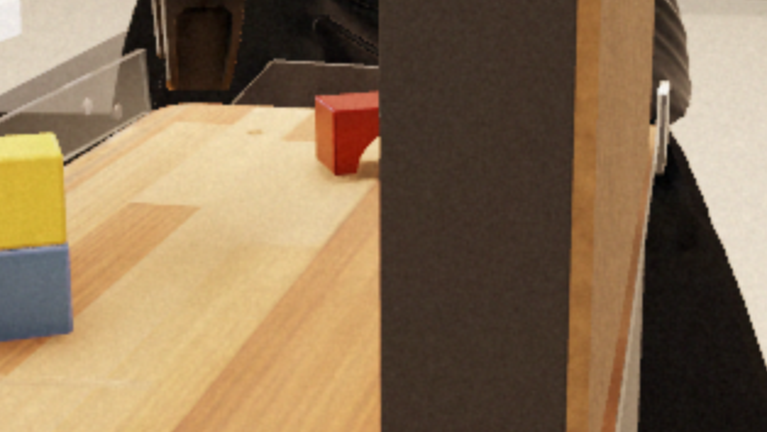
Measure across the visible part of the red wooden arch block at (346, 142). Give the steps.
Real span ~ 3.5 cm
Endpoints: (346, 95), (346, 175)
Apparent span = 175 - 95 = 80 px
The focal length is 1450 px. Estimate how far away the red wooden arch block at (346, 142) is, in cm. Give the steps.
Distance = focal length * real span / apparent span = 1450 * 3.5 / 80 = 63.4 cm
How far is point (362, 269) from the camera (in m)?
0.51
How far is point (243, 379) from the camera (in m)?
0.42
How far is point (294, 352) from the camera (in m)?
0.44
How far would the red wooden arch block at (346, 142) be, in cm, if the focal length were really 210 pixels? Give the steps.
Distance = focal length * real span / apparent span = 210 * 3.5 / 80 = 9.2 cm
